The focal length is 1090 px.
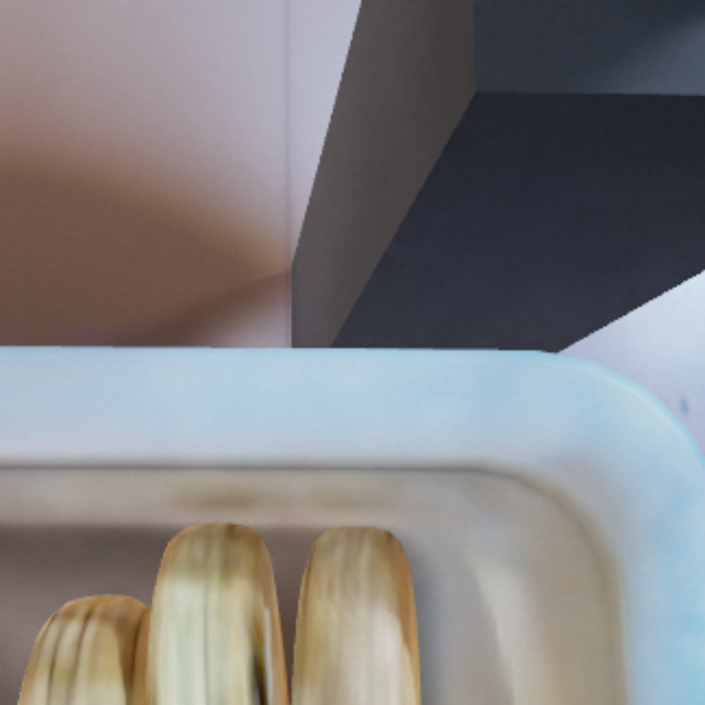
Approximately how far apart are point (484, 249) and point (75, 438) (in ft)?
1.004

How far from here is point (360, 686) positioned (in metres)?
0.167

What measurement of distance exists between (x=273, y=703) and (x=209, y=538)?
3.3cm

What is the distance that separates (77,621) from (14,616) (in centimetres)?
6.8

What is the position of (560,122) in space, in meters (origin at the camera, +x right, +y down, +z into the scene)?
(0.057, -0.064, 0.310)

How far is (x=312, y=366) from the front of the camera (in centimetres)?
15.8

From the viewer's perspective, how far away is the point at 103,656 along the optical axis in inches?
6.93

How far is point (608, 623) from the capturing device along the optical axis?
0.160 m

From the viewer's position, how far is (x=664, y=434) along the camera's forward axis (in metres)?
0.162

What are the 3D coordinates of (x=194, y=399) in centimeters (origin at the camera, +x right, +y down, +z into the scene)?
(-2.3, 0.7, 15.5)

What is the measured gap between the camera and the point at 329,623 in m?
0.176

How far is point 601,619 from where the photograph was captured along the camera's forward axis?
0.162 m

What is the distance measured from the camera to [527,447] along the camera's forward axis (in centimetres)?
16.0

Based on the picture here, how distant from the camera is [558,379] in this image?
0.531 ft

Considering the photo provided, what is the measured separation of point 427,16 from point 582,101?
0.266 ft

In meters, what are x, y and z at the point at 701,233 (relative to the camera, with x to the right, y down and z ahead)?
(0.130, -0.044, 0.424)

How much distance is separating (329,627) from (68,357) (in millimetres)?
61
